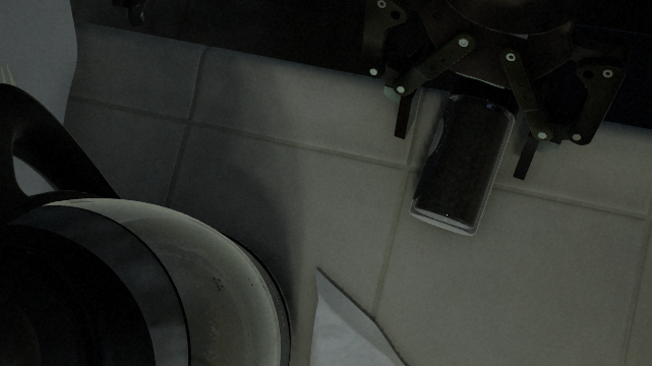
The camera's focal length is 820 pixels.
Looking at this photo, what's the depth of the small cylindrical container at 451,196? Roughly is fine. Answer: 48 cm
Which has the lower depth value, the surface at 91,7 or the surface at 182,103? Answer: The surface at 182,103
If I'm looking through this camera, how far away is the surface at 370,234? Roughly is fine. Answer: 53 cm
What's the camera's distance to the surface at 279,115? Roughly is fine. Answer: 56 cm
how far away is the surface at 40,339 from the camera in this shot
Roughly is fine. Answer: 30 cm
